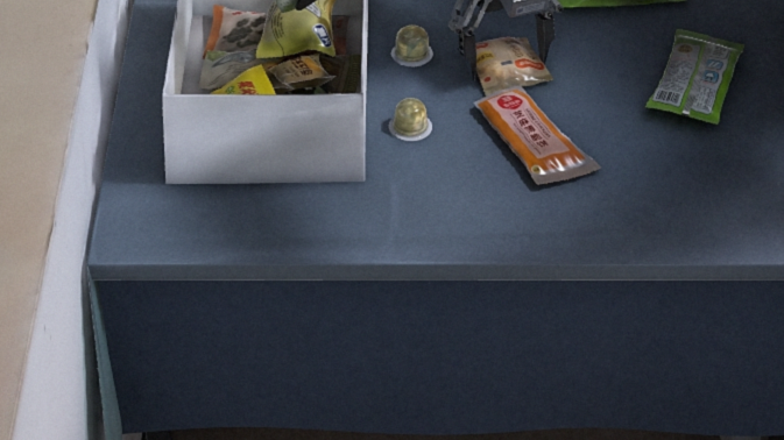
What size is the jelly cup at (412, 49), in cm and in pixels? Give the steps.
Actual span ≈ 4.7 cm
Edges: (412, 25), (412, 66)
Span in the image = 66 - 25 = 41 px
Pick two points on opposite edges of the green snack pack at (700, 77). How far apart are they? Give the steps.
Actual span ≈ 7.2 cm
Edges: (666, 66), (727, 87)
Span in the image = √((727 - 666)² + (87 - 66)²) = 65 px
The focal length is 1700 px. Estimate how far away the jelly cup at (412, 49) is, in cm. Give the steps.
Distance = focal length × actual span / span in the image = 1700 × 4.7 / 41 = 194.9 cm
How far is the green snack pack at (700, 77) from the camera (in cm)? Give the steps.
Distance = focal length × actual span / span in the image = 1700 × 7.2 / 65 = 188.3 cm
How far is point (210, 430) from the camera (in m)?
2.287
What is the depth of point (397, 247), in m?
1.732
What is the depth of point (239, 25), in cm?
196.1
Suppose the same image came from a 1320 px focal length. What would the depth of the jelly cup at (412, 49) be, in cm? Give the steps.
Distance = focal length × actual span / span in the image = 1320 × 4.7 / 41 = 151.3 cm
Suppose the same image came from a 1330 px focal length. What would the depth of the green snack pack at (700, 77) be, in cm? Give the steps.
Distance = focal length × actual span / span in the image = 1330 × 7.2 / 65 = 147.3 cm
